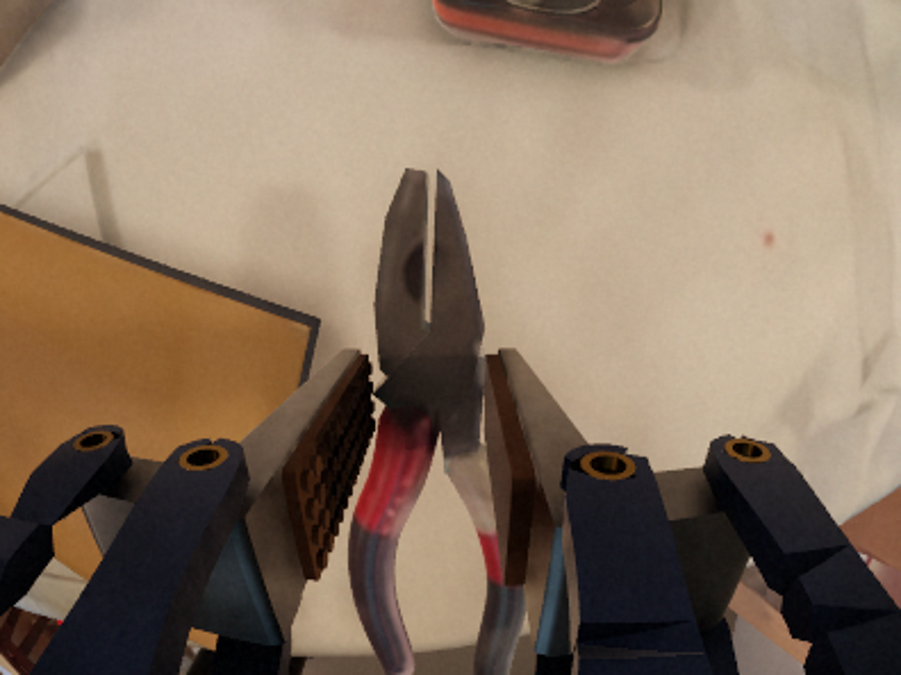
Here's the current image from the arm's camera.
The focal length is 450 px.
Q: sideways move needed to align with the point at 28,310, in centimeters? Number only. Count left as positive.
A: +18.5
Q: How far must I push the gripper forward so the fingertips line up with the point at 28,310, in centimeters? Number only.
A: 3.8
Q: Where does the point at 28,310 lie vertically with respect to the gripper's line of approach, according to the wrist camera, in centimeters? Number only. Positive means down.
A: -1.6
